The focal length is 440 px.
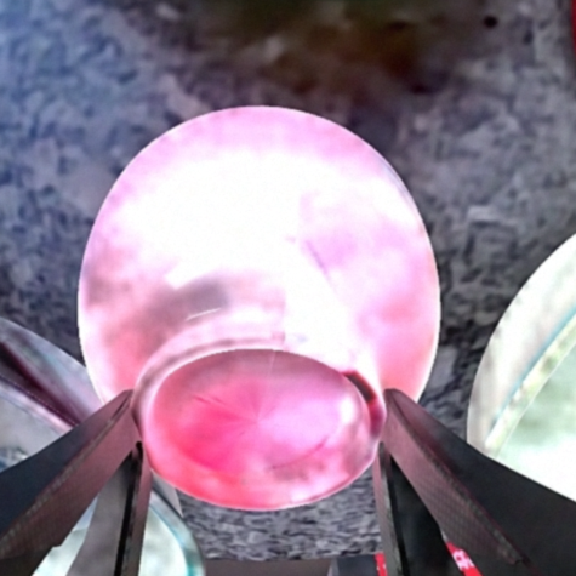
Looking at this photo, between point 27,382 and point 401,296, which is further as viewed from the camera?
point 27,382

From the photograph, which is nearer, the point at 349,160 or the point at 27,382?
the point at 349,160

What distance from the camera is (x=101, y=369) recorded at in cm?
9.9

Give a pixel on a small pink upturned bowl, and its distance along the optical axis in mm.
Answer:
(304, 307), 87 mm

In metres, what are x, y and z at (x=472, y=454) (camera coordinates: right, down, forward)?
(0.030, 0.028, 0.066)

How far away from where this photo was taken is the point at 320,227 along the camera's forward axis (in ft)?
0.294

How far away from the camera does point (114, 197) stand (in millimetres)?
112

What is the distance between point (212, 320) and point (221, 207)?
0.076ft

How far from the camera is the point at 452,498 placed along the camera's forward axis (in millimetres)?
56

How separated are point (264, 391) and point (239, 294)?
22 mm

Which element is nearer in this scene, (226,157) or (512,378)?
(226,157)

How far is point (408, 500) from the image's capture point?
85 millimetres

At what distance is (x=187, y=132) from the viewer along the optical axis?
0.381 ft

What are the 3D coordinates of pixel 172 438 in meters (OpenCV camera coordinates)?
(-0.027, 0.036, 0.099)

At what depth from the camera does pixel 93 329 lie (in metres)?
0.098

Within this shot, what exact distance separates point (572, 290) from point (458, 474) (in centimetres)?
12.2

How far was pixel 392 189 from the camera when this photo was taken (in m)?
0.113

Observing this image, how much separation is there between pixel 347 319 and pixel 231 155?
4.6cm
